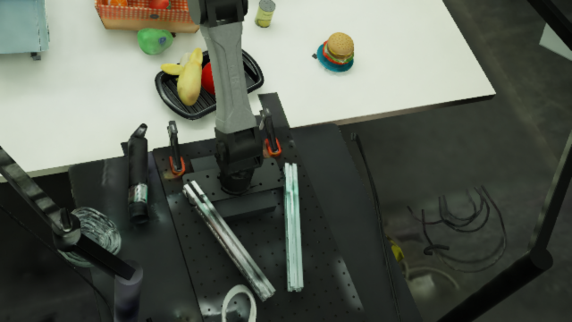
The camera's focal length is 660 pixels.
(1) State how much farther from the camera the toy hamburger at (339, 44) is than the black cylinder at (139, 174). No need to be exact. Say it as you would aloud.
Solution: thirty-six centimetres
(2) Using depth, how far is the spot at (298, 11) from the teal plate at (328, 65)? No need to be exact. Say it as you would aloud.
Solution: nineteen centimetres
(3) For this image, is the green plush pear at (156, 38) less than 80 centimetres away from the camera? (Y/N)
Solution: N
